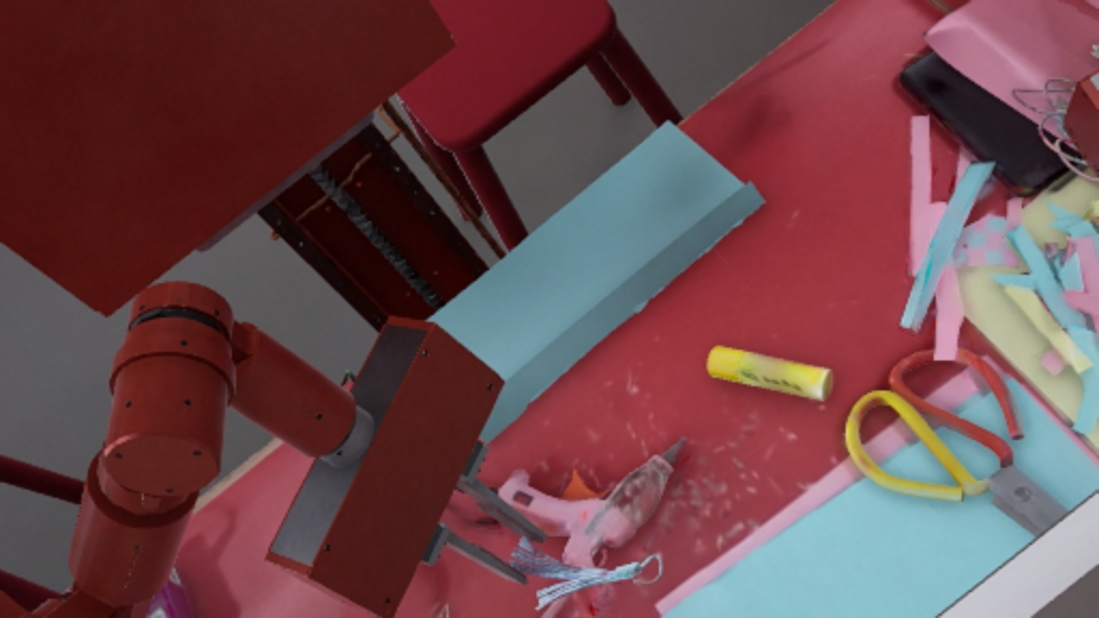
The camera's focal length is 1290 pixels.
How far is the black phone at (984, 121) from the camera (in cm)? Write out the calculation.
Actual size ≈ 4.9 cm
Endpoints: (962, 145), (1004, 102)
Size in the image = √((1004 − 962)² + (145 − 102)²) = 60 px
Distance = focal length × actual size / size in the image = 1290 × 4.9 / 60 = 105.4 cm
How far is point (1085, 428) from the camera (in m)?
0.875
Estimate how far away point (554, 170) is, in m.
2.158
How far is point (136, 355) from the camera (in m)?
0.613
